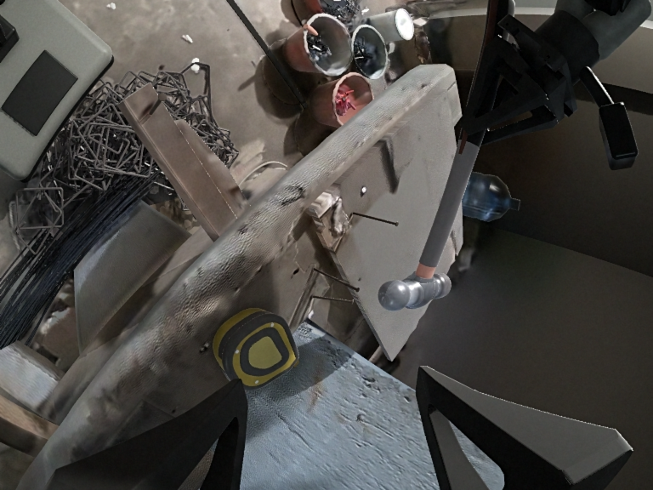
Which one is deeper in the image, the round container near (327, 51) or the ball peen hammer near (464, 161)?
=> The round container is the farther one.
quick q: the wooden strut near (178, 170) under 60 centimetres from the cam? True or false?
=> True.
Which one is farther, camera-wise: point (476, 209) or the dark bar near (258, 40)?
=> My answer is point (476, 209).
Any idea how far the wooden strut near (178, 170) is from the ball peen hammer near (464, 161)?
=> Looks like 25.9 centimetres.
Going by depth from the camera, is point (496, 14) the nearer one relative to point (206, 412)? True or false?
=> False.
